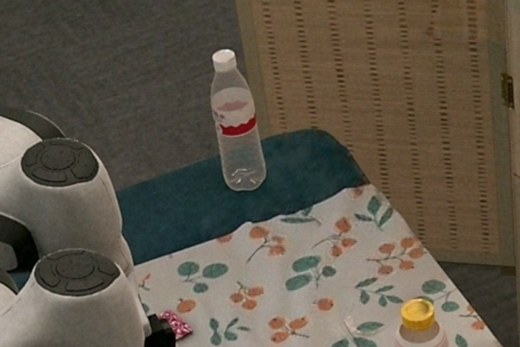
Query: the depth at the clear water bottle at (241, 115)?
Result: about 2.49 m
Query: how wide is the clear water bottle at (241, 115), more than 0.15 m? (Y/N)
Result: N
